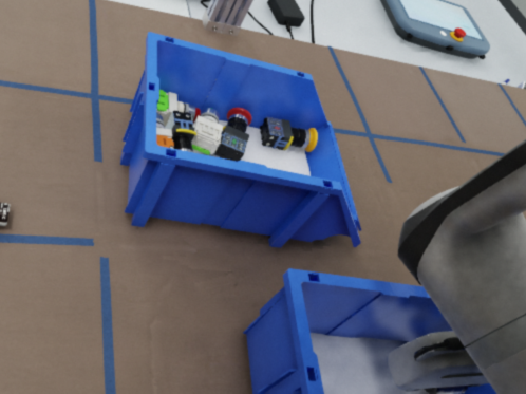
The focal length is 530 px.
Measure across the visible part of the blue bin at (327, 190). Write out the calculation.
True size ≈ 22.7 cm
Opposite edges: (235, 230), (261, 61)
Size in pixels = √((261 - 235)² + (230 - 61)²) = 171 px
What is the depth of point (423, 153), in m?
0.963
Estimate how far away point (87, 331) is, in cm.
55.1
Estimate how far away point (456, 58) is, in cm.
141.5
